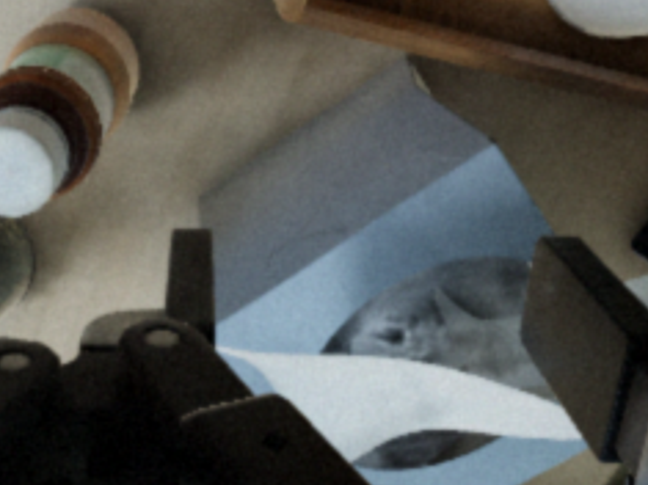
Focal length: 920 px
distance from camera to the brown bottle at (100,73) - 327 millimetres
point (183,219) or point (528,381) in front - point (528,381)
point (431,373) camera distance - 220 millimetres
